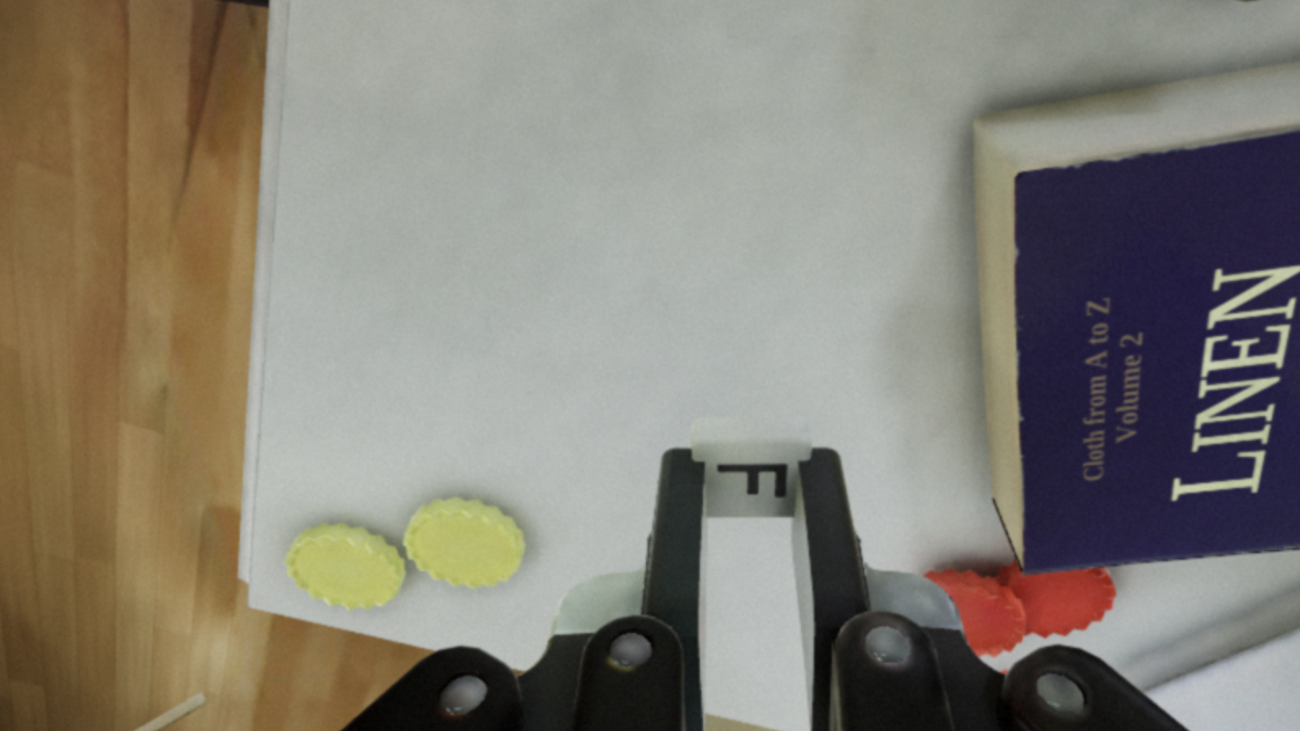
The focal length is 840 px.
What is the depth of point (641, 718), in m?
0.089
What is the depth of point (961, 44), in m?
0.154
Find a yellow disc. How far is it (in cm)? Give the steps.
Pixel: (477, 532)
Endpoints: (407, 525), (521, 559)
Apparent span = sqrt((521 - 407)^2 + (559 - 525)^2) = 119 px
Physical span: about 3.2 cm
Depth = focal length * physical span / apparent span = 840 * 3.2 / 119 = 22.6 cm
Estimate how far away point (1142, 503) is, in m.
0.177
